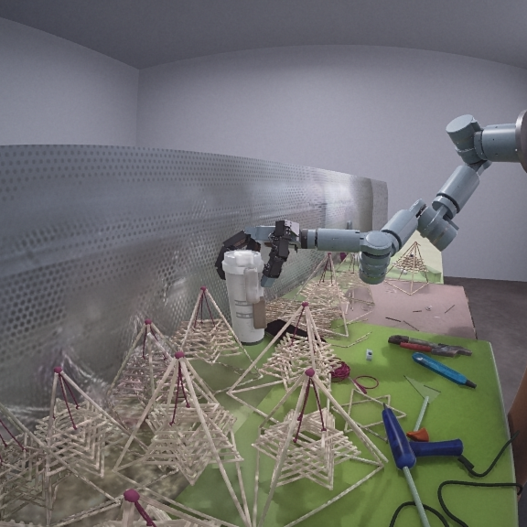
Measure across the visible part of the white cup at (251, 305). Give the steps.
Real size ~ 7.3 cm
Edge pixels: (230, 309), (265, 304)
Apparent size = sqrt((265 - 230)**2 + (309 - 304)**2) = 35 px
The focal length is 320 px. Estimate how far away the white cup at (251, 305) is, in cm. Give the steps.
Depth = focal length * real size / apparent size = 320 * 7.3 / 35 = 66.7 cm
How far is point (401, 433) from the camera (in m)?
0.380
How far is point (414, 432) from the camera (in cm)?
39.1
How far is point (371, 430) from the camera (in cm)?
42.2
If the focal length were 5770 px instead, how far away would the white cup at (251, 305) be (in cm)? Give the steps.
Depth = focal length * real size / apparent size = 5770 * 7.3 / 35 = 1203.5 cm
